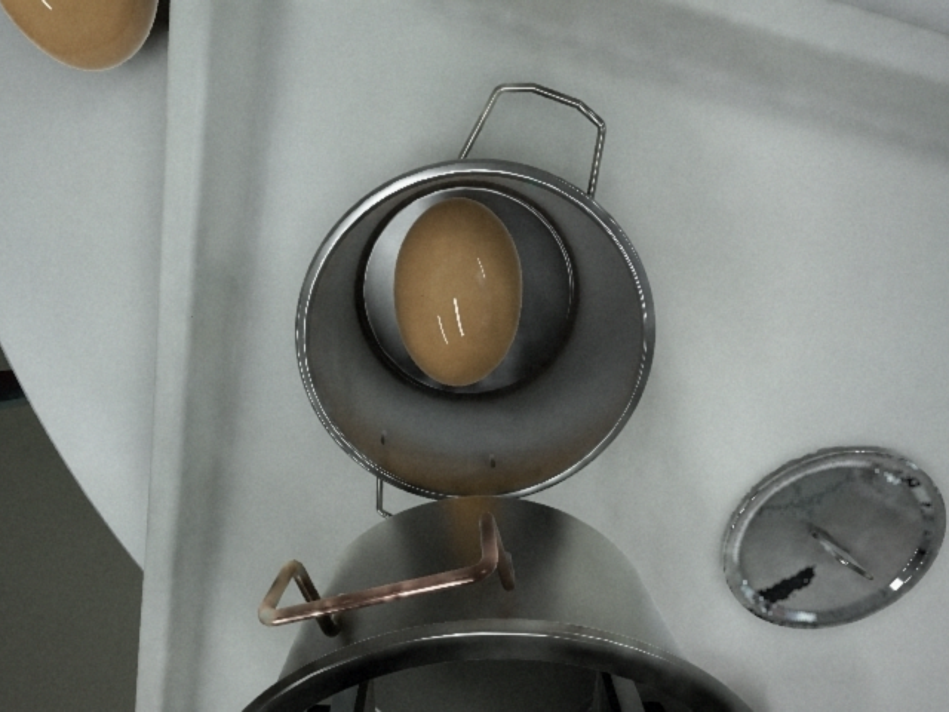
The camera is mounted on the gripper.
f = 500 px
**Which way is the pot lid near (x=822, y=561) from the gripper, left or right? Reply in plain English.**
Aligning the TCP with the pot lid near (x=822, y=561) requires a shift to the right.

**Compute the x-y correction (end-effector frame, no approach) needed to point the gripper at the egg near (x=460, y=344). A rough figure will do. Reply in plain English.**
The sideways and vertical offset from the gripper's axis to the egg near (x=460, y=344) is 0.00 m left and 0.06 m up.

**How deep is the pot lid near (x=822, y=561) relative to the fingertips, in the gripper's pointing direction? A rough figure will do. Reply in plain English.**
Measured along the approach axis, the fingertips are short of the pot lid near (x=822, y=561) by 0.10 m.

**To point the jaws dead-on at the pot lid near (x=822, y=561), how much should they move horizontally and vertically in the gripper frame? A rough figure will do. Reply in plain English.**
The sideways and vertical offset from the gripper's axis to the pot lid near (x=822, y=561) is 0.17 m right and 0.06 m down.

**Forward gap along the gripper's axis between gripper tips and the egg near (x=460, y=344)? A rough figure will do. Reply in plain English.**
The fingertips would draw even with the egg near (x=460, y=344) after a forward move of 0.06 m.

